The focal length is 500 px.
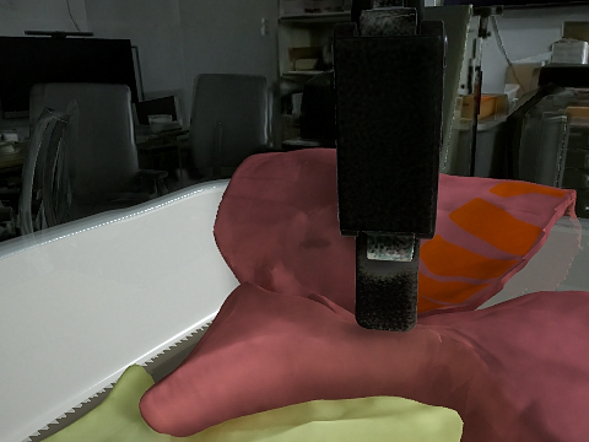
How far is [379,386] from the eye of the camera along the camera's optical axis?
204 millimetres

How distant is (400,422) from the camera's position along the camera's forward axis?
168mm

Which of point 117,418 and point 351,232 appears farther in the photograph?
point 117,418

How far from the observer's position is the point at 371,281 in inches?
6.82

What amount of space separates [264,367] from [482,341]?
86 millimetres

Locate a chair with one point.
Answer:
[55, 181]

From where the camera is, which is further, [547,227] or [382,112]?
[547,227]

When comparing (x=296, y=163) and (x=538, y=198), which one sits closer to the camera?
(x=538, y=198)

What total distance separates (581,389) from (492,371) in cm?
2.8

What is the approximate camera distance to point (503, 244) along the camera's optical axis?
233 mm

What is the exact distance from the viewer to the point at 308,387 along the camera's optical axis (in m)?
0.208

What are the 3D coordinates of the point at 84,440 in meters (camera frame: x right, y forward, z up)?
(-0.084, 0.205, -0.088)

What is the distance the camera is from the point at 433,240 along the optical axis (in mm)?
251

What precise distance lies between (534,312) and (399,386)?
61 mm

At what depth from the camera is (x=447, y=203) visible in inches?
10.19

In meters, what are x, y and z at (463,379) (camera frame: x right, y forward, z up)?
(0.064, 0.187, -0.061)

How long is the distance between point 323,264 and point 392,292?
8.9 cm

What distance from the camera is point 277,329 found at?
0.205 metres
